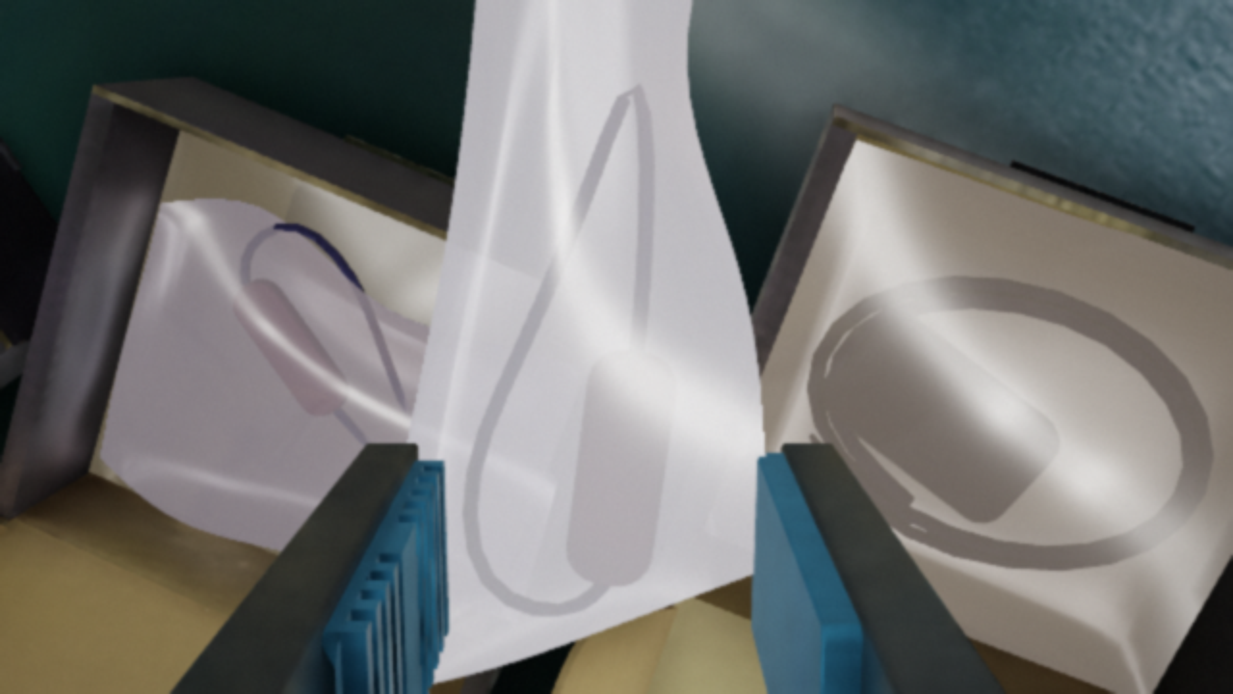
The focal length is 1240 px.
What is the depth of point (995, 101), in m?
0.225
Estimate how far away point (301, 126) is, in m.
0.244
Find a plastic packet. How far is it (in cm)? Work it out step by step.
Location: (605, 326)
Edges: (426, 345), (749, 309)
Span in pixels = √((749 - 426)² + (345 - 309)²) = 325 px
Actual span ≈ 3.5 cm
Distance from the camera = focal length × actual span / span in pixels = 1240 × 3.5 / 325 = 13.4 cm
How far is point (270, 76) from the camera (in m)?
0.247
